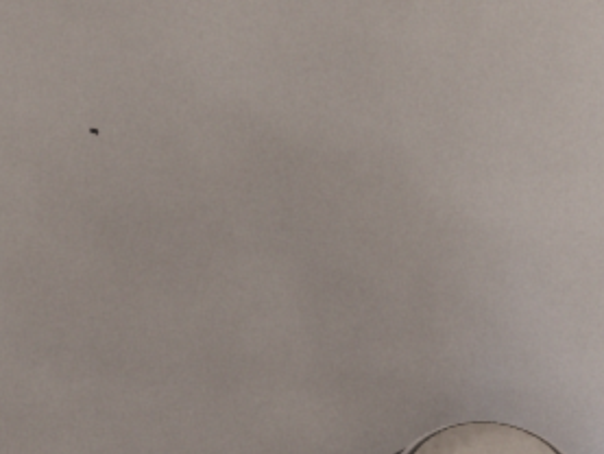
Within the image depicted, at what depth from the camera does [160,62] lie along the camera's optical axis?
0.404 feet

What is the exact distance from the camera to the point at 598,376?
0.137 meters

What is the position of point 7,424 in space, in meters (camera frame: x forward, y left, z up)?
(0.151, 0.058, -0.040)

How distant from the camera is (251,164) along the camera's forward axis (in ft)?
0.419

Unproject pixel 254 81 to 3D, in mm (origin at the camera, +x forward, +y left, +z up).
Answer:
(123, 7, 24)

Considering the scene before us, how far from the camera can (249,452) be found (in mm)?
149

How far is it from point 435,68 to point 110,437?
98mm

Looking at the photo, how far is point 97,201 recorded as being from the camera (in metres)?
0.133

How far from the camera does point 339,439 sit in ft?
0.482

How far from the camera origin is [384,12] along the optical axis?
0.117m

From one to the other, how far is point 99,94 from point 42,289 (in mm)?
39

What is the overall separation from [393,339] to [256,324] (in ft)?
0.088

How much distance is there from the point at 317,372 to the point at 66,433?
53 millimetres

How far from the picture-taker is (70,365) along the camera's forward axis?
145 mm

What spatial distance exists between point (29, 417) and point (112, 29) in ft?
0.258

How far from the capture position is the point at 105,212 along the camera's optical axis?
13.3 cm

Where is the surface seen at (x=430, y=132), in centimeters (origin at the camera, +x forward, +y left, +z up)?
(12.3, -2.3, 1.6)
